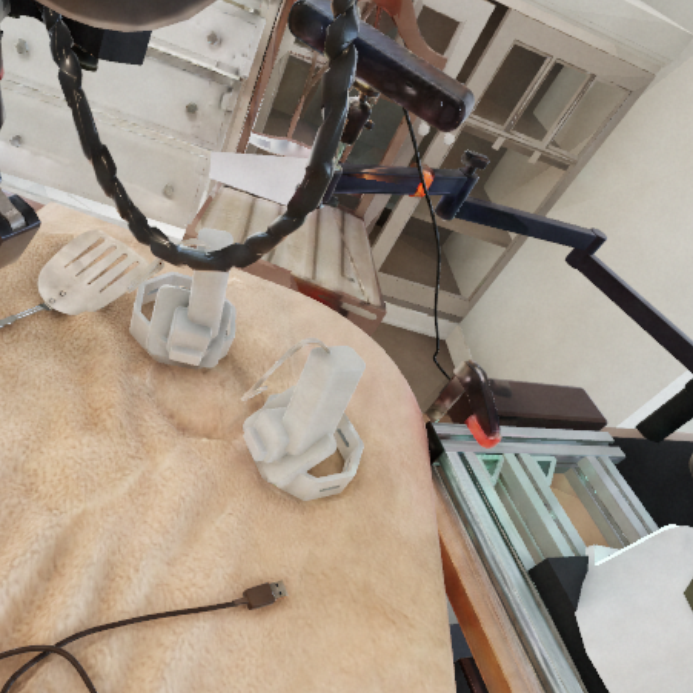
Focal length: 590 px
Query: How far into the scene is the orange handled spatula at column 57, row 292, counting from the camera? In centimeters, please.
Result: 48.4
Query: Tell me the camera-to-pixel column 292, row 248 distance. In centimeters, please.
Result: 141.0
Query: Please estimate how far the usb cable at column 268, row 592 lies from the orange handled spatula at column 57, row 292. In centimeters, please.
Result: 31.0
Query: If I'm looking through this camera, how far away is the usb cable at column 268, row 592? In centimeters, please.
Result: 37.7
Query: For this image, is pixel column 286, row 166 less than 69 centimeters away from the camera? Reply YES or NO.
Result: NO
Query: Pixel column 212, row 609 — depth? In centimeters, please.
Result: 35.2
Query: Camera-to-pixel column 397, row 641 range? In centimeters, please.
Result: 40.3
